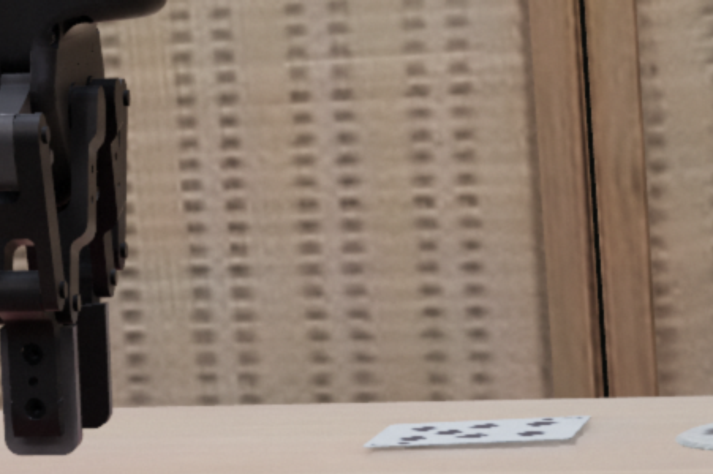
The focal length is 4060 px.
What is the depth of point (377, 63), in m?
2.141
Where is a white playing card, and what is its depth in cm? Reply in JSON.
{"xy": [535, 432], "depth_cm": 167.5}
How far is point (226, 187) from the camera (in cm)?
219.3
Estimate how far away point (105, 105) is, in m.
1.181
